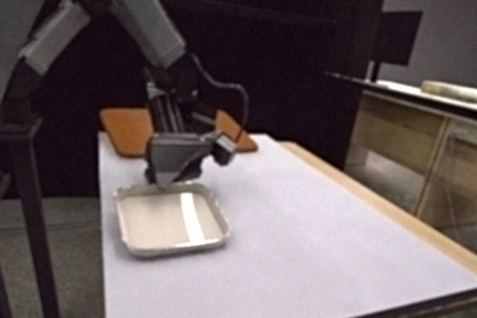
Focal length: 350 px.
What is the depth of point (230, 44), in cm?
179.1
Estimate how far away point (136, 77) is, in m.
1.744
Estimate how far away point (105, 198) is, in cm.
60.5
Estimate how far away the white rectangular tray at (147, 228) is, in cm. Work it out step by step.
Actual size: about 15.1 cm
Opposite edges: (119, 223), (220, 209)
Size in the image = sqrt((220 - 119)^2 + (223 - 209)^2) = 102 px
Distance = focal length * actual size / size in the image = 350 * 15.1 / 102 = 51.8 cm
